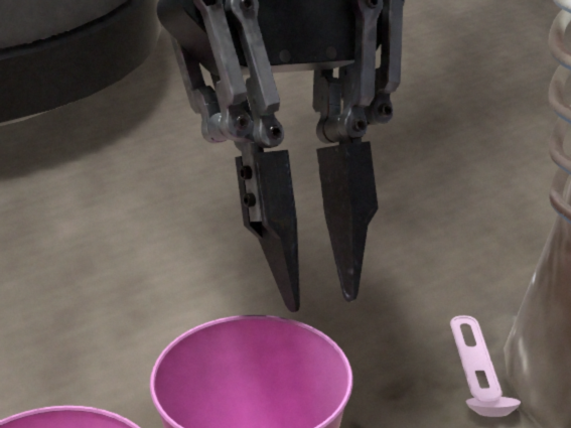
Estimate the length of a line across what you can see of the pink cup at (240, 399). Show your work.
True size: about 7.8 cm
Edges: (152, 399), (348, 399)
Apparent size = 348 - 152 = 196 px
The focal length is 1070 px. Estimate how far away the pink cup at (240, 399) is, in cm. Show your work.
Depth = focal length * true size / apparent size = 1070 * 7.8 / 196 = 42.6 cm
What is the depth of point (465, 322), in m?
0.567
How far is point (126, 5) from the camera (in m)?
0.707
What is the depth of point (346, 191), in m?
0.403
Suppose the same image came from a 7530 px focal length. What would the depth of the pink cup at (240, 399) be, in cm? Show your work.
Depth = focal length * true size / apparent size = 7530 * 7.8 / 196 = 299.7 cm
